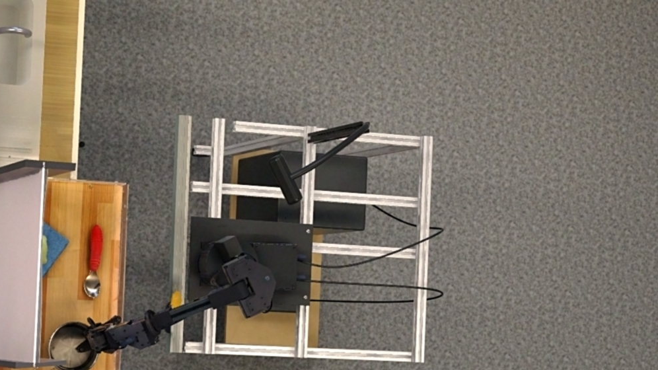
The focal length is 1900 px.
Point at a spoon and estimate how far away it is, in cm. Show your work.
Pixel: (94, 281)
Edge pixels: (91, 297), (95, 225)
Span in pixels = √((95 - 91)² + (297 - 225)²) = 72 px
True span ≈ 13.7 cm
Distance = focal length × true span / span in pixels = 1900 × 13.7 / 72 = 361.5 cm
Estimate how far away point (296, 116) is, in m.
4.409
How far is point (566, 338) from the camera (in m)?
4.639
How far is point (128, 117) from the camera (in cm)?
426.9
